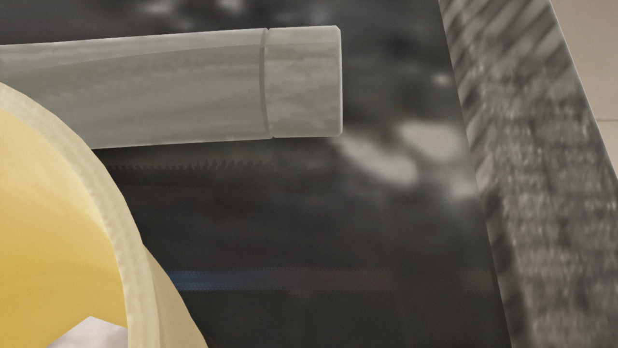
the spot at pixel <109, 40> depth (from camera): 14.7cm.
the spot at pixel <273, 69> vs the spot at pixel <14, 139> depth delta: 6.3cm.
relative depth the spot at pixel <222, 75> wrt the spot at pixel <5, 137>: 6.3cm.
